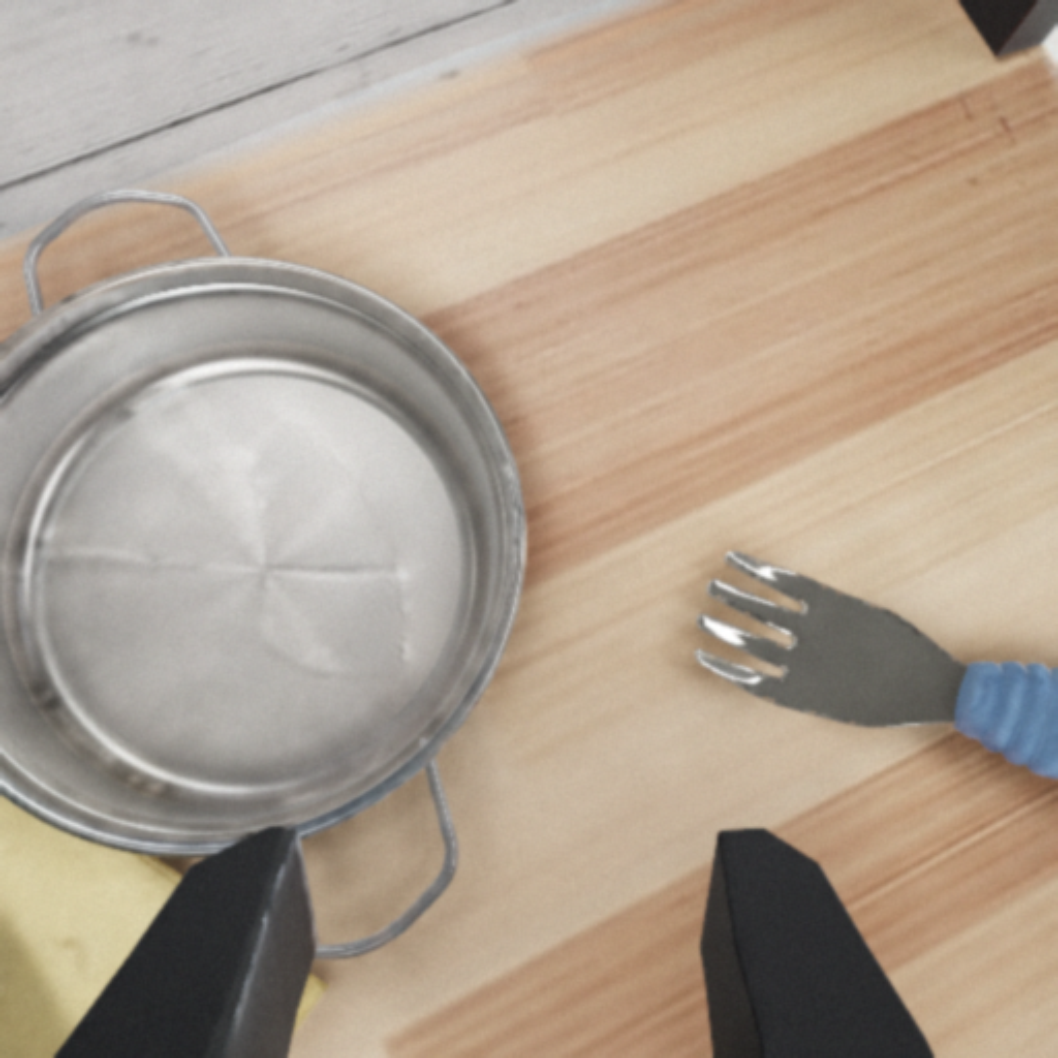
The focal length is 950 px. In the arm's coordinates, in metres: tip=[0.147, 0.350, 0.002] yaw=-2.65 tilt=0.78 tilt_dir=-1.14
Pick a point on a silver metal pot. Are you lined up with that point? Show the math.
Silver metal pot: pixel (339, 525)
Going straight down, the gripper lands at: (493, 846)
Gap right in the picture ≈ -0.030 m
Gap up in the picture ≈ 0.059 m
Picture right, in the arm's axes = (cos(yaw), sin(yaw)) = (cos(-2.65), sin(-2.65)) = (-0.882, -0.472)
Picture up, in the arm's axes = (-sin(yaw), cos(yaw)) = (0.472, -0.882)
Move = gap right · picture right + gap up · picture up = -0.030 · (-0.882, -0.472) + 0.059 · (0.472, -0.882) = (0.054, -0.038) m
New position = tip + move = (0.147, 0.350) + (0.054, -0.038) = (0.201, 0.312) m
Distance to move = √(0.054² + (-0.038)²) = 0.066 m
Lined up (within 0.02 m)? 0.066 ≥ 0.02, so no
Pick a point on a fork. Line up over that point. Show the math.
Fork: pixel (850, 635)
Going straight down, the gripper lands at: (493, 846)
Gap right in the picture ≈ 0.069 m
Gap up in the picture ≈ 0.039 m
Picture right, in the arm's axes = (cos(yaw), sin(yaw)) = (cos(-2.65), sin(-2.65)) = (-0.882, -0.472)
Picture up, in the arm's axes = (-sin(yaw), cos(yaw)) = (0.472, -0.882)
Move = gap right · picture right + gap up · picture up = 0.069 · (-0.882, -0.472) + 0.039 · (0.472, -0.882) = (-0.042, -0.067) m
New position = tip + move = (0.147, 0.350) + (-0.042, -0.067) = (0.105, 0.283) m
Distance to move = √((-0.042)² + (-0.067)²) = 0.079 m
Lined up to begin with (within 0.02 m)? 0.079 ≥ 0.02, so no
